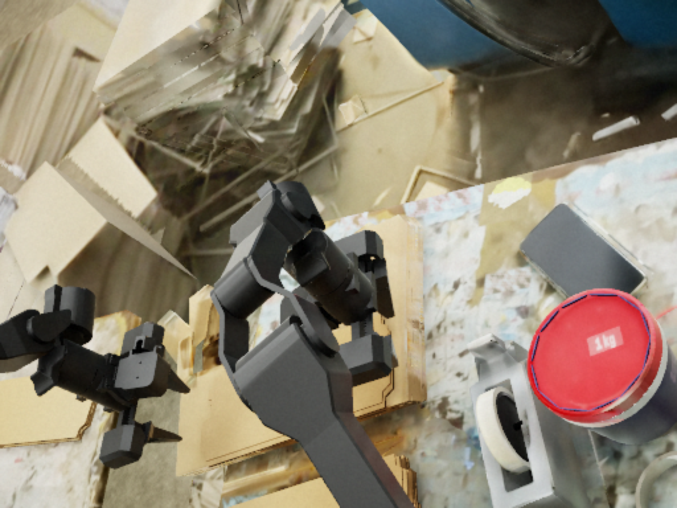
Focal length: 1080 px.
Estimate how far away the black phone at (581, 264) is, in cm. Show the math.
Real size ≈ 7.5 cm
Opposite edges: (560, 289), (605, 238)
Size in the image = √((605 − 560)² + (289 − 238)²) = 68 px
Distance from the camera = focal length × real size ÷ size in the image = 1080 × 7.5 ÷ 68 = 119.1 cm
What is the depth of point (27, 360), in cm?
125.4
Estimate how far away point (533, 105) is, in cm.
239.8
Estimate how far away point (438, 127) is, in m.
2.562
